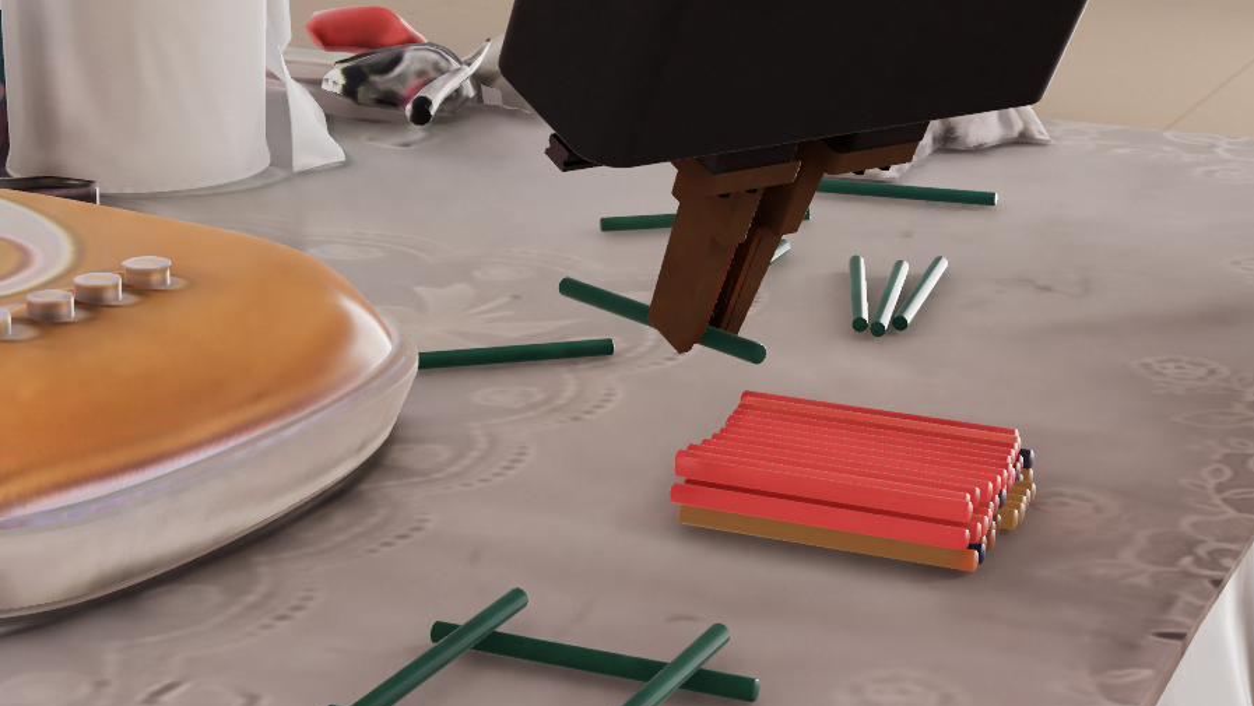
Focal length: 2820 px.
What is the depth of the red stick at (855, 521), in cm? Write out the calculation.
True span ≈ 7.6 cm
Opposite edges: (669, 491), (968, 540)
Span in the image = √((968 - 669)² + (540 - 491)²) = 303 px
Distance from the camera = focal length × true span / span in the image = 2820 × 7.6 / 303 = 70.7 cm
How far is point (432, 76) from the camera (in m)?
1.130
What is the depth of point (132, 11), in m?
1.000
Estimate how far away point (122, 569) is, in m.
0.628
